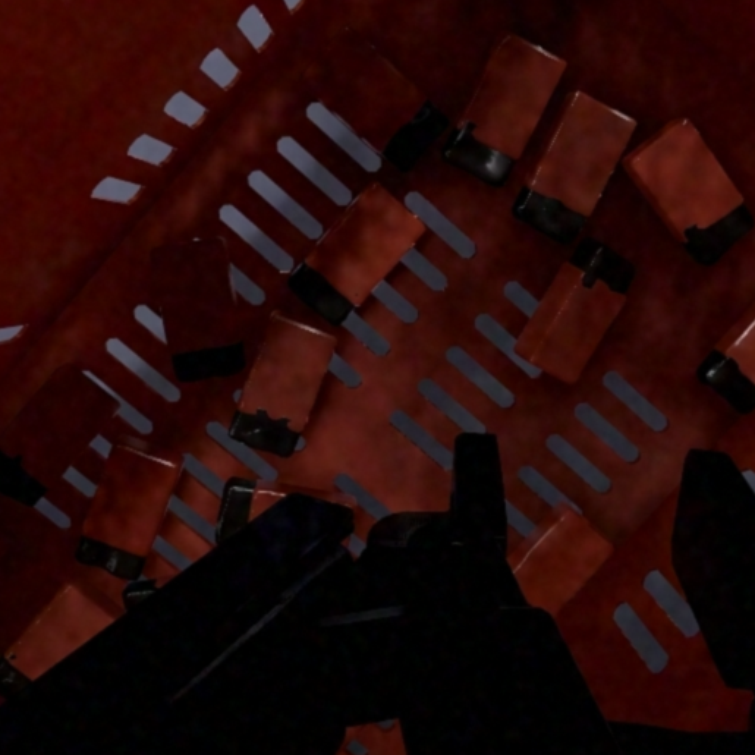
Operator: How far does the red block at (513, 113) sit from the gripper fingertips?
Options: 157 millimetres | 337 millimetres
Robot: 157 millimetres
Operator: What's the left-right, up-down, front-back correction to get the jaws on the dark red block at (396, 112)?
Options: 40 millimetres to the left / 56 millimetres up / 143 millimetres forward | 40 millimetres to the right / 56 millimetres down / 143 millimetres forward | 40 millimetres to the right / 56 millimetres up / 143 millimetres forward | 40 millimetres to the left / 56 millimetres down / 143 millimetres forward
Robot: 40 millimetres to the left / 56 millimetres up / 143 millimetres forward
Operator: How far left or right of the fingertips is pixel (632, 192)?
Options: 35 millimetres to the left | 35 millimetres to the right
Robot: 35 millimetres to the right
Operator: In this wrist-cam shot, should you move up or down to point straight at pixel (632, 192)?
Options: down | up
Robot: up
